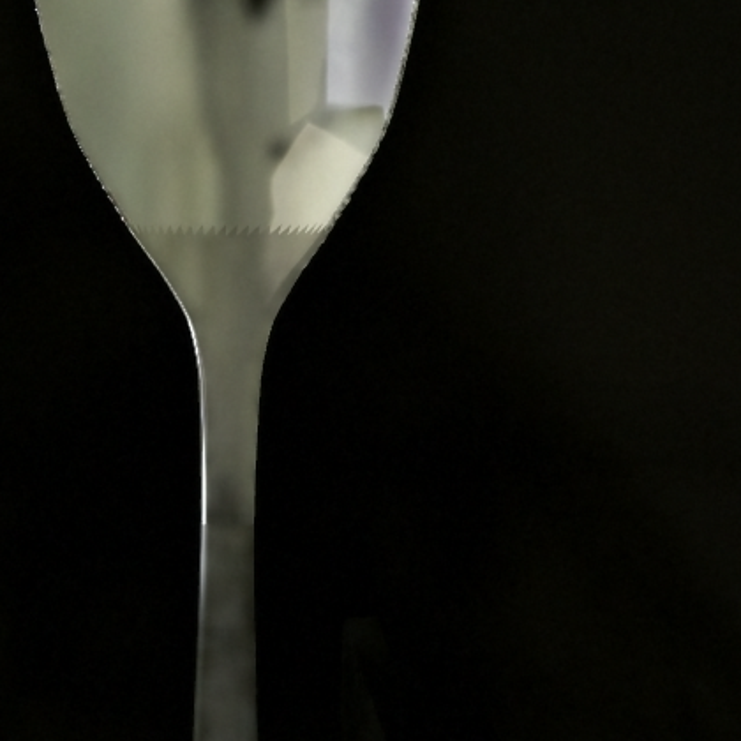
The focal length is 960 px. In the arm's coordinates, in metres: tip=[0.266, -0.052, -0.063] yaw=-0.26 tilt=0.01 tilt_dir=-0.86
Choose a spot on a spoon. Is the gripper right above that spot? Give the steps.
Spoon: at (295, 43)
Spot straight below the gripper: (181, 667)
Offset right in the picture ~ 0.012 m
Offset up in the picture ~ 0.061 m
Picture right, in the arm's axes = (cos(yaw), sin(yaw)) = (cos(-0.26), sin(-0.26)) = (0.966, -0.257)
Picture up, in the arm's axes = (-sin(yaw), cos(yaw)) = (0.257, 0.966)
Move = offset right * picture right + offset up * picture up = 0.012 * (0.966, -0.257) + 0.061 * (0.257, 0.966) = (0.027, 0.056) m
New position = tip + move = (0.266, -0.052) + (0.027, 0.056) = (0.293, 0.004) m
Distance to move = sqrt(0.027**2 + 0.056**2) = 0.062 m
Lined up (within 0.02 m)? 0.062 >= 0.02, so no
